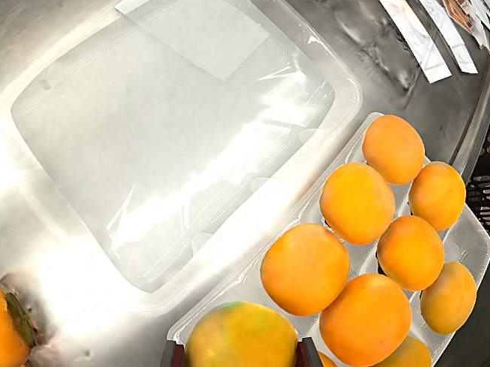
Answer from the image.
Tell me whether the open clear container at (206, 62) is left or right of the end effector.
Left.
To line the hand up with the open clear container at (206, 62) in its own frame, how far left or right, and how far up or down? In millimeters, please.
Left by 17 millimeters, up by 122 millimeters.
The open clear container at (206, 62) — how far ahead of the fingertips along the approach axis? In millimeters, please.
121 millimeters.
